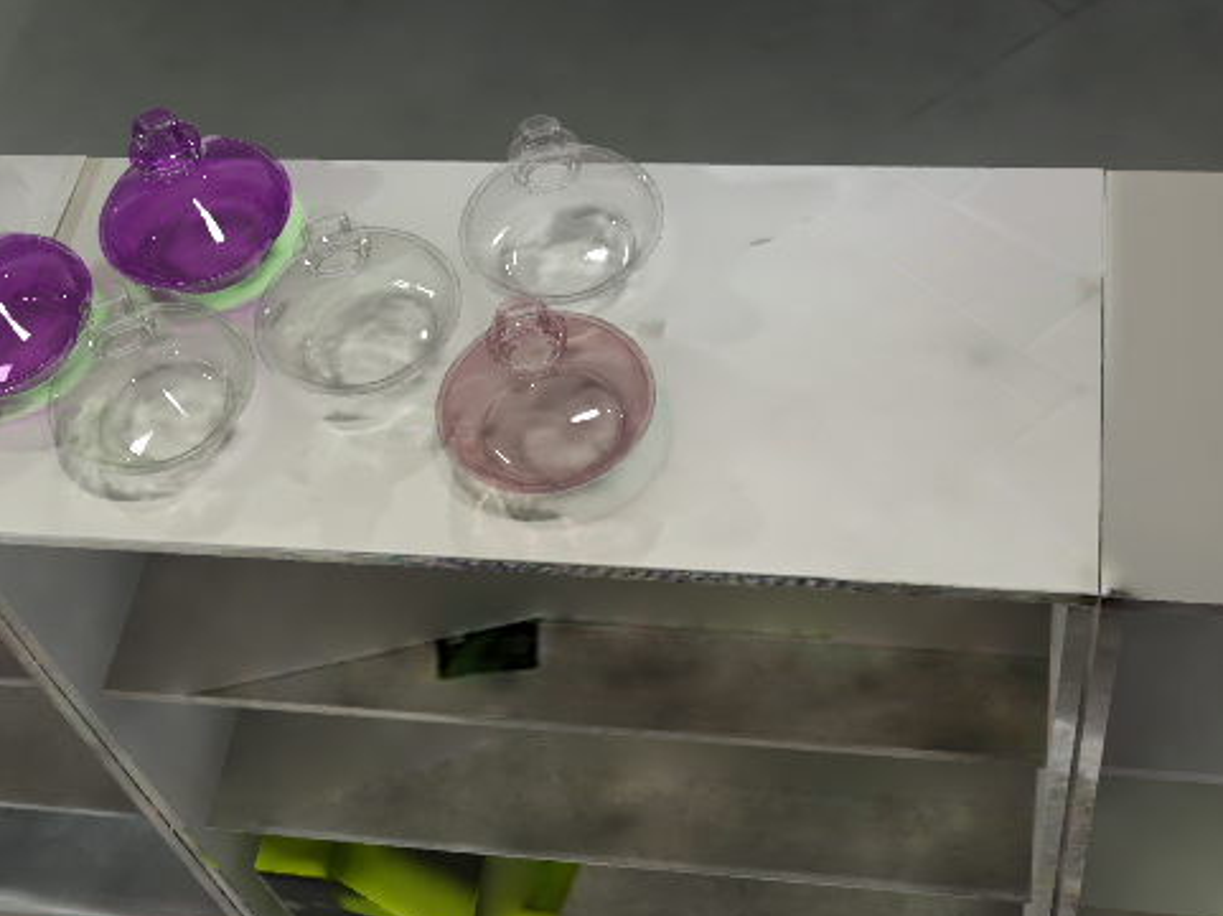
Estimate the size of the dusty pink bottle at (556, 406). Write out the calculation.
True size: about 14.0 cm
Edges: (448, 370), (642, 435)
Size in pixels = sqrt((642 - 448)^2 + (435 - 370)^2) = 205 px
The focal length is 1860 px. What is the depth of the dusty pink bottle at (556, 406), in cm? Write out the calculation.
Distance from the camera = focal length * true size / size in pixels = 1860 * 14.0 / 205 = 127.0 cm
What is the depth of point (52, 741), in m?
1.807
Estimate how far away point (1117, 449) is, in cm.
119.1
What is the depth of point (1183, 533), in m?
1.149
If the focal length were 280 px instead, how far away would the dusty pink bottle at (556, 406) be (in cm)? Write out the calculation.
Distance from the camera = focal length * true size / size in pixels = 280 * 14.0 / 205 = 19.1 cm
